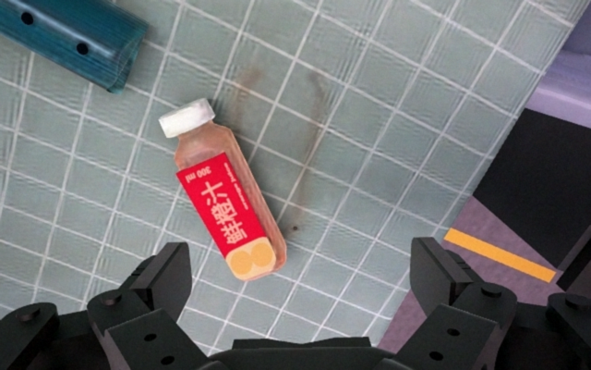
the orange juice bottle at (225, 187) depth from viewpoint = 29.7 cm.
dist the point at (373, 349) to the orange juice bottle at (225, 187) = 22.9 cm.
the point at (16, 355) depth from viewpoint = 8.0 cm.
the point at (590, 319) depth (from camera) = 8.8 cm.
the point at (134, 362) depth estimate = 7.0 cm.
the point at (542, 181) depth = 44.7 cm.
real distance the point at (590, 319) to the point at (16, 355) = 12.8 cm.
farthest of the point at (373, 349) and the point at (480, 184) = The point at (480, 184).
